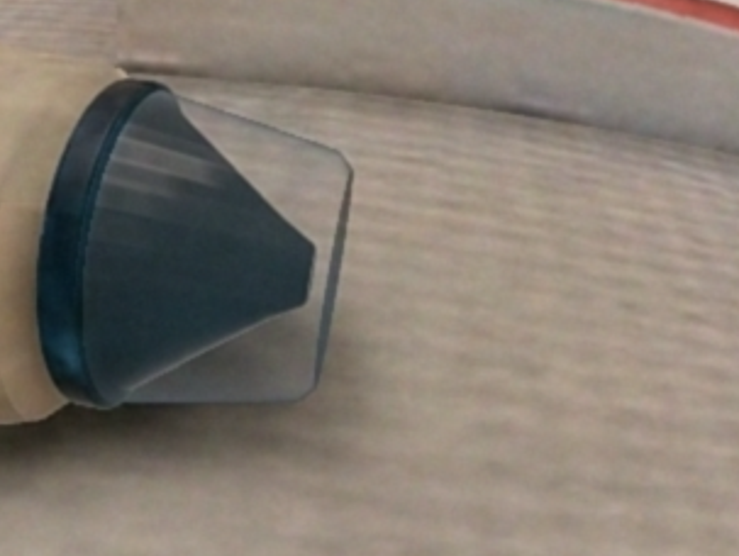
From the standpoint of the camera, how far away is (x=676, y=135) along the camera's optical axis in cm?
20.6

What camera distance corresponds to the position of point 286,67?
195 mm

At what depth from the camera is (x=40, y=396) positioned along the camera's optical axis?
92 mm

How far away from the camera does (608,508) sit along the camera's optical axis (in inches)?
4.16

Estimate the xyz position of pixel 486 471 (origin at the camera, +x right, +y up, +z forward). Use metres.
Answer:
(0.017, -0.028, 0.109)

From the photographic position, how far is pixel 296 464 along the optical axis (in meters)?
0.106

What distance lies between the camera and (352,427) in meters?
0.112

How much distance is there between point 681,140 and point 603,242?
2.72 inches

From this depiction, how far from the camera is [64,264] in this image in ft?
0.266

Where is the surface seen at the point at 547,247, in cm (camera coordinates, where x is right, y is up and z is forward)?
(3.7, 0.6, 15.6)

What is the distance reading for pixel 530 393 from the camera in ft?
0.401

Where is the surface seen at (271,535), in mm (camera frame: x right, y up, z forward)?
(-13, -33, 96)

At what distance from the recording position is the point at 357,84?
198 mm
